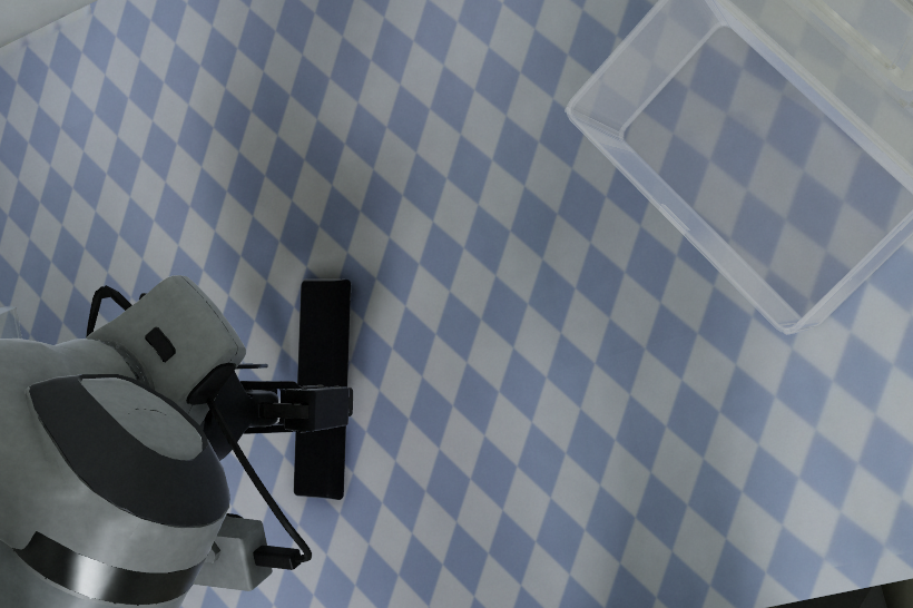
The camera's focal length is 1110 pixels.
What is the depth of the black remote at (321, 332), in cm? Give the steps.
Physical span: about 3.9 cm
Edges: (299, 332), (349, 333)
Span in the image = sqrt((349 - 299)^2 + (333 - 332)^2) = 50 px
Distance from the camera = focal length * physical span / span in the image = 1110 * 3.9 / 50 = 86.6 cm
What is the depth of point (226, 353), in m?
0.62
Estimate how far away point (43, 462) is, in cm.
50.8
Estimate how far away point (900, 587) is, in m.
1.39
